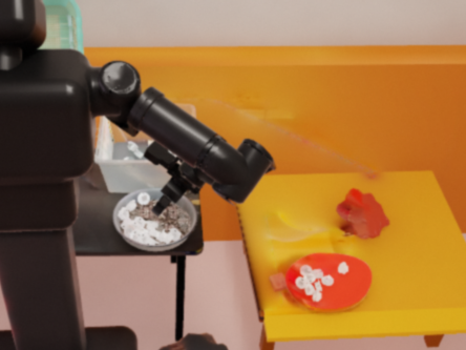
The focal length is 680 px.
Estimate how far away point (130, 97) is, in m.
1.350
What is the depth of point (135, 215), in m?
1.927
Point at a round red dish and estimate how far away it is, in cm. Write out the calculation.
Pixel: (339, 299)
Edge pixels: (285, 282), (371, 282)
Size in pixels = 371 - 285 = 86 px
Physical size ~ 26.0 cm
Distance = focal length * physical size / size in pixels = 680 * 26.0 / 86 = 205.6 cm
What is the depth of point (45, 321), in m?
1.750
